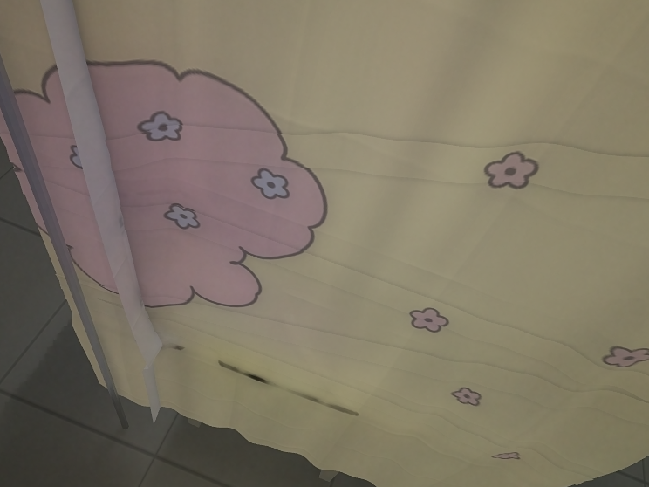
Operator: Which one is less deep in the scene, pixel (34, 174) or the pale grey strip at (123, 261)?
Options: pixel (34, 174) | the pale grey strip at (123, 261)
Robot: pixel (34, 174)
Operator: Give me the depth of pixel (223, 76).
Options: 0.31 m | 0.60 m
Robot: 0.60 m
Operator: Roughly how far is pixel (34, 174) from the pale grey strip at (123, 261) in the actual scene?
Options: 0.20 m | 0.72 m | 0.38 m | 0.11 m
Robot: 0.20 m
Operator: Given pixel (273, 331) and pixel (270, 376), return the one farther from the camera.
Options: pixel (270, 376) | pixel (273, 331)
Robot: pixel (270, 376)
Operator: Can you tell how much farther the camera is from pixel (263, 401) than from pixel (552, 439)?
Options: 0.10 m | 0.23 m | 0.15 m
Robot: 0.23 m
